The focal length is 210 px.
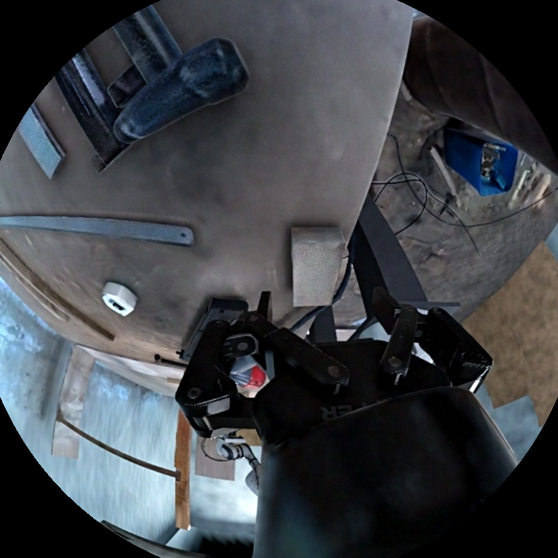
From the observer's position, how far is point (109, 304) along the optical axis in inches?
11.81

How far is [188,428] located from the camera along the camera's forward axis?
538 mm

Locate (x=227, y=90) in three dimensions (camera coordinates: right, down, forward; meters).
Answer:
(-0.031, -0.114, 0.087)

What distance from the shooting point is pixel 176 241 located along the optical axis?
0.228 metres

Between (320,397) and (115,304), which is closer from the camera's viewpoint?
(320,397)

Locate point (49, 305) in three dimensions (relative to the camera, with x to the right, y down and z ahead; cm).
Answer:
(-72.4, 8.4, 36.6)

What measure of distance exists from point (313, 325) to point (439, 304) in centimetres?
73.6

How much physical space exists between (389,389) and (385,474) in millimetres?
49

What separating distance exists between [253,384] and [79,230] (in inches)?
21.27

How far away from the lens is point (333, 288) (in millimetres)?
257

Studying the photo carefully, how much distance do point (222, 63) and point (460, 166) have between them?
1315mm

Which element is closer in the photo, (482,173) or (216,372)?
(216,372)

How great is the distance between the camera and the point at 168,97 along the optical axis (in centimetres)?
8.1

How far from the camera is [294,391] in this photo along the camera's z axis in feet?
0.220

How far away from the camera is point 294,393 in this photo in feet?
0.218

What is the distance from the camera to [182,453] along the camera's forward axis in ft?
1.561

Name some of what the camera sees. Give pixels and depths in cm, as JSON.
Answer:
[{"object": "grey block", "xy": [319, 253], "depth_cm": 21.2}, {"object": "thin wooden strip", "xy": [76, 317], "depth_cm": 38.1}, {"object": "white tape measure", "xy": [120, 295], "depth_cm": 28.7}, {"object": "blue bucket", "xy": [470, 152], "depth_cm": 57.4}, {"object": "metal ruler", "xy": [107, 228], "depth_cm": 20.2}]

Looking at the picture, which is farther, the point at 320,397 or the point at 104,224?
the point at 104,224
